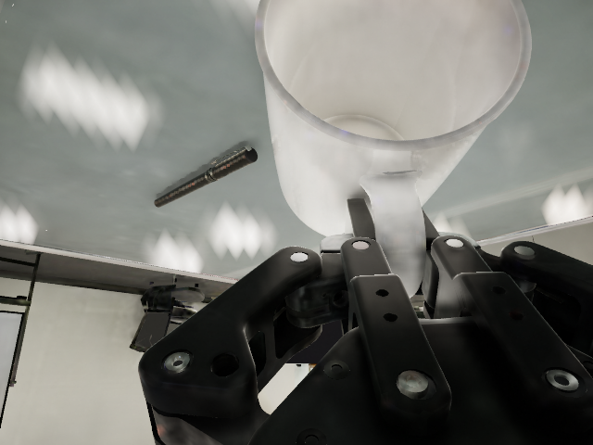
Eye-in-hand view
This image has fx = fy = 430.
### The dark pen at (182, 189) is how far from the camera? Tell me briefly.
The distance between the lens and the dark pen at (182, 189) is 14 inches.

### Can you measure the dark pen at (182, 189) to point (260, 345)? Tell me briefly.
Going straight from the dark pen at (182, 189) to point (260, 345) covers 10 inches.

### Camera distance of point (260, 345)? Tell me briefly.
From where the picture was taken, point (260, 345) is about 4 inches away.

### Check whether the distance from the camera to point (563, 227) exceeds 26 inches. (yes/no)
No.

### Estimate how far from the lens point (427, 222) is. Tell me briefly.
Point (427, 222) is at a depth of 6 inches.

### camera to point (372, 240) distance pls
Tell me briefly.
The distance between the lens and point (372, 240) is 5 inches.

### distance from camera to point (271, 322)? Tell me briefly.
Along the camera's viewing axis, point (271, 322) is 4 inches out.

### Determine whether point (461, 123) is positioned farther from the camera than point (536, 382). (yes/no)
Yes.

